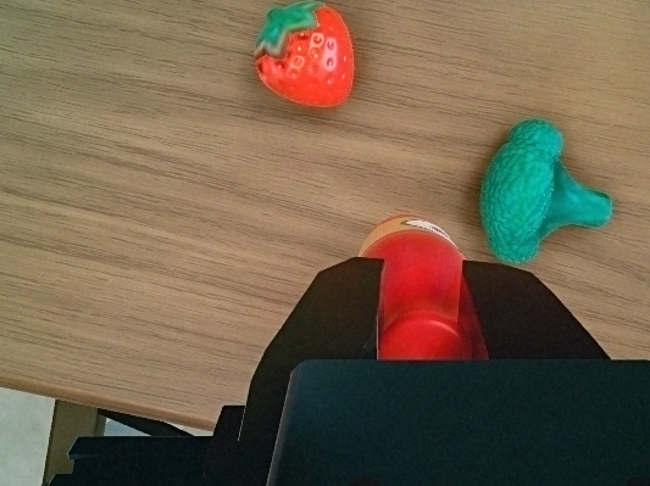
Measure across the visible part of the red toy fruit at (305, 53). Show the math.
Real size ≈ 3.7 cm
Endpoints: (253, 53), (353, 53)
Apparent size = 353 - 253 = 100 px
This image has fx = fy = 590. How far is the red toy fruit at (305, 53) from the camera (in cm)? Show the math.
Depth = focal length * real size / apparent size = 590 * 3.7 / 100 = 21.8 cm
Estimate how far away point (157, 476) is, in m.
0.073
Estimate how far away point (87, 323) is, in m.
0.266
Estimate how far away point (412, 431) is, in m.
0.037
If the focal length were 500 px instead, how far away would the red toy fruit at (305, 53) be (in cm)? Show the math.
Depth = focal length * real size / apparent size = 500 * 3.7 / 100 = 18.5 cm
